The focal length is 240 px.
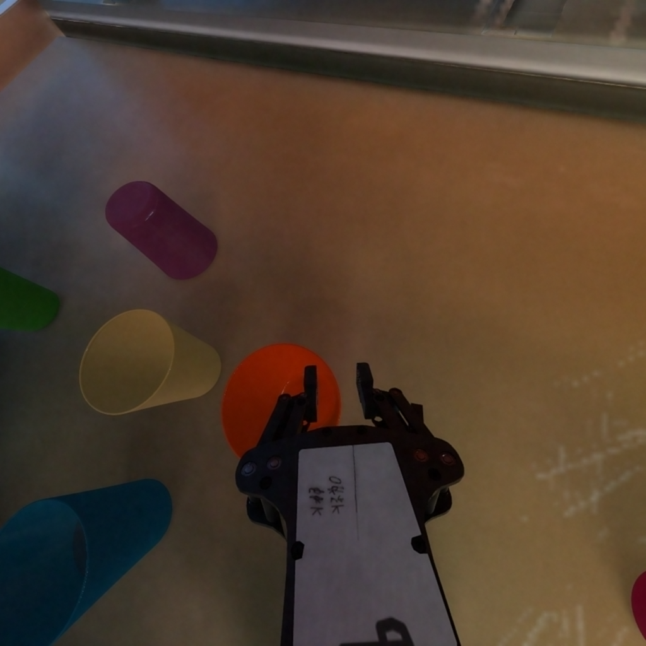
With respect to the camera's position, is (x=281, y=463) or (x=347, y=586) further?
(x=281, y=463)

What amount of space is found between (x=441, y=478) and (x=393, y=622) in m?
0.043

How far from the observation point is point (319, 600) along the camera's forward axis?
0.211ft

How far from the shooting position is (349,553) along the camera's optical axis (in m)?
0.073

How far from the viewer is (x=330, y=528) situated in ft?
0.257

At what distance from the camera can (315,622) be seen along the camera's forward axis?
61 mm

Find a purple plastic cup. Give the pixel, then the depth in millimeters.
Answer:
[152,215], 226 millimeters

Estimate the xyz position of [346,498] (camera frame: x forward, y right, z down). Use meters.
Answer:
(0.086, 0.008, 0.062)

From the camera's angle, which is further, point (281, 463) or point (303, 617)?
point (281, 463)

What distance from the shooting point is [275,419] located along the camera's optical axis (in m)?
0.123

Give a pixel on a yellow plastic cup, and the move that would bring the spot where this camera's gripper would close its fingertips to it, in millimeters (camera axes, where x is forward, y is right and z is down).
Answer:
(175,361), offset (15, -118, -8)

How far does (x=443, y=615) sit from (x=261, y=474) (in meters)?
0.066

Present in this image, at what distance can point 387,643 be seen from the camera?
0.190 feet

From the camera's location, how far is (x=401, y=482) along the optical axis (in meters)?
0.090

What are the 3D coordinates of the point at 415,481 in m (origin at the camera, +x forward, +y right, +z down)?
(0.090, 0.034, 0.059)

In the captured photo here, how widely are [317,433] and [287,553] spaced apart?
43 millimetres

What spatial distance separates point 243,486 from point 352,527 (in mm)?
42

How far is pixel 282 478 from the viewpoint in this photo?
0.305 ft
